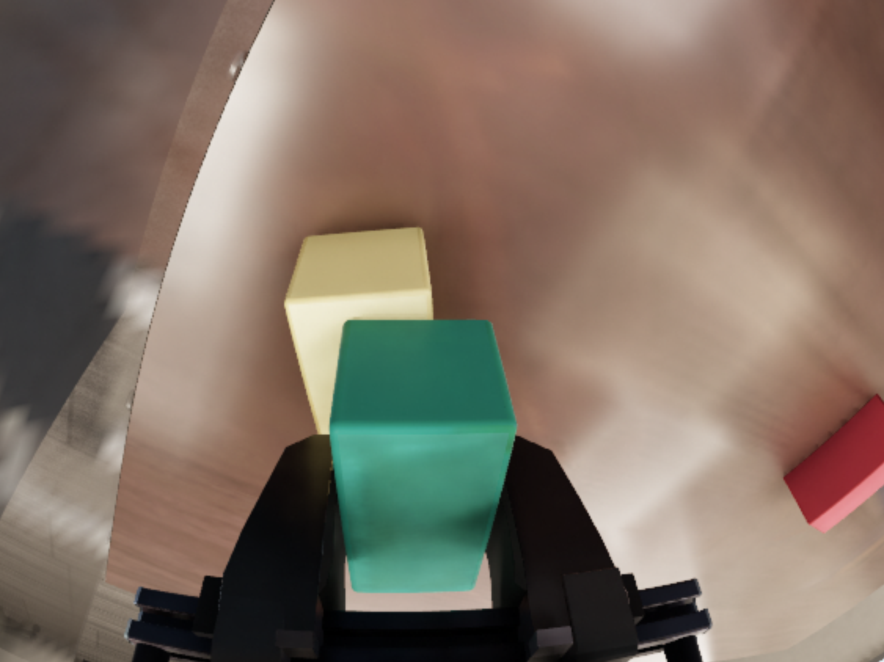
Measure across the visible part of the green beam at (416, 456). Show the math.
True size ≈ 2.8 cm
Opposite edges: (333, 456), (509, 456)
Size in pixels = 509 - 333 = 176 px
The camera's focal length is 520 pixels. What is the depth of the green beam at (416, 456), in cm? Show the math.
Depth = focal length · true size / size in pixels = 520 · 2.8 / 176 = 8.3 cm
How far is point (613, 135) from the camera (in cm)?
10.8
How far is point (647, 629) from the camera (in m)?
0.066
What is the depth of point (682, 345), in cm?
14.2
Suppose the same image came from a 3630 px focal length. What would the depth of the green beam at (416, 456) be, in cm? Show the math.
Depth = focal length · true size / size in pixels = 3630 · 2.8 / 176 = 57.8 cm
